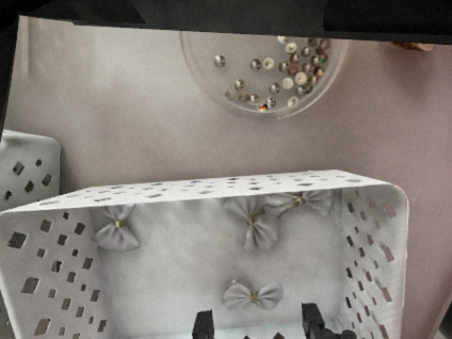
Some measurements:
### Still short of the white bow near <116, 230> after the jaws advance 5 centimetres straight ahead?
No

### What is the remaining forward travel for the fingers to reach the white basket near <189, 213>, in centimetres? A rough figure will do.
3 centimetres or so.

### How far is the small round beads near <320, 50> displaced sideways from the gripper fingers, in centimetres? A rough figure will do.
Just about 4 centimetres to the right.

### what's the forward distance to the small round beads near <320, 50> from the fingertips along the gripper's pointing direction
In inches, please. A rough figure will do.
1 inch ahead.

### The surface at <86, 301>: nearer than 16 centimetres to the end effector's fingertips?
Yes

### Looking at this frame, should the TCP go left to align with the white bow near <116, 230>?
Yes

